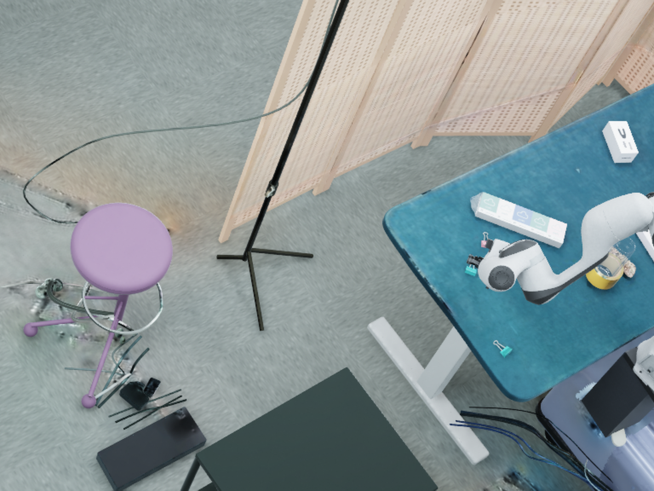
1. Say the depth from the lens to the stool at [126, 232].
about 4.24 m
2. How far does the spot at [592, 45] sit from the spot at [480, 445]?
about 1.47 m
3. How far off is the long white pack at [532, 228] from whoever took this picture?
about 4.45 m
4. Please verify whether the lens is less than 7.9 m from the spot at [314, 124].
yes
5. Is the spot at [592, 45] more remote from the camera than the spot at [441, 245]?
yes
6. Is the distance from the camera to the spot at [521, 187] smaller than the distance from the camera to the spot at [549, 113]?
yes
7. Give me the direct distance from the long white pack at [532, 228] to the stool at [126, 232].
about 1.24 m
